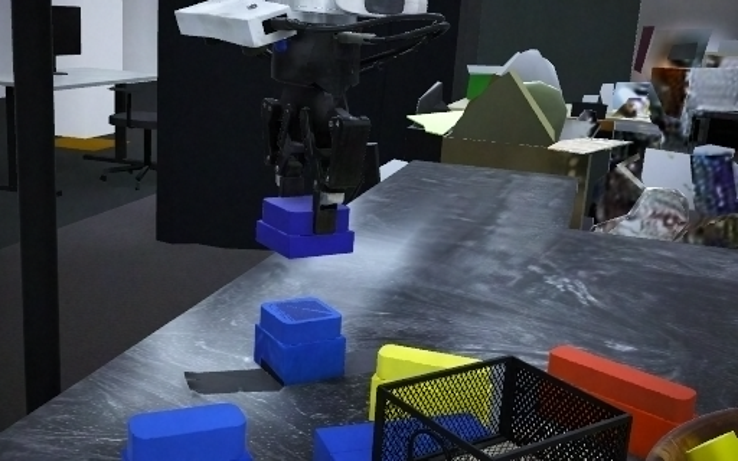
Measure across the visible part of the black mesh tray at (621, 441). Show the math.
Real size ≈ 14.1 cm
Edges: (374, 407), (616, 407)
Size in pixels = 616 − 374 = 242 px
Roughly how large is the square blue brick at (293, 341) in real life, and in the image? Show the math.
Real size ≈ 8.8 cm
Edges: (253, 347), (343, 335)
Size in pixels = √((343 − 253)² + (347 − 335)²) = 91 px
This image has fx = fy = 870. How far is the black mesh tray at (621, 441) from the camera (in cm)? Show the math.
Depth = focal length × real size ÷ size in pixels = 870 × 14.1 ÷ 242 = 50.7 cm
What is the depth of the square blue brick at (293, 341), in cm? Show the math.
Depth = focal length × real size ÷ size in pixels = 870 × 8.8 ÷ 91 = 84.1 cm
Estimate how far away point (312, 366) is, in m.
0.79
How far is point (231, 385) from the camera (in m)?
0.78
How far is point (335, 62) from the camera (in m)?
0.70
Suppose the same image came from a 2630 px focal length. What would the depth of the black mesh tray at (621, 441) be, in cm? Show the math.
Depth = focal length × real size ÷ size in pixels = 2630 × 14.1 ÷ 242 = 153.2 cm
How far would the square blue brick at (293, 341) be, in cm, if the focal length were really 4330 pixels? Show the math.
Depth = focal length × real size ÷ size in pixels = 4330 × 8.8 ÷ 91 = 418.7 cm
